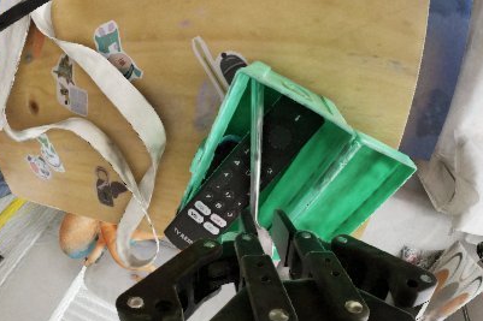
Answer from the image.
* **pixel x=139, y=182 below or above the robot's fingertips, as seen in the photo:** Above
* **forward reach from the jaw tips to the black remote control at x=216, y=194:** 30 millimetres
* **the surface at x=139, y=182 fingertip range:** 172 millimetres
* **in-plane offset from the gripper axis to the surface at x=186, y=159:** Left: 57 millimetres; up: 23 millimetres
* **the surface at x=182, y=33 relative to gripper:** Left: 54 millimetres; up: 134 millimetres; forward: 52 millimetres
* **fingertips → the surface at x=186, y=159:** 114 millimetres
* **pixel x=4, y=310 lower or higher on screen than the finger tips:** Lower
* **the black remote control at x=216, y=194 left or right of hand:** Left
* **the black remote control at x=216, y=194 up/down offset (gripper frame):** Up: 10 millimetres
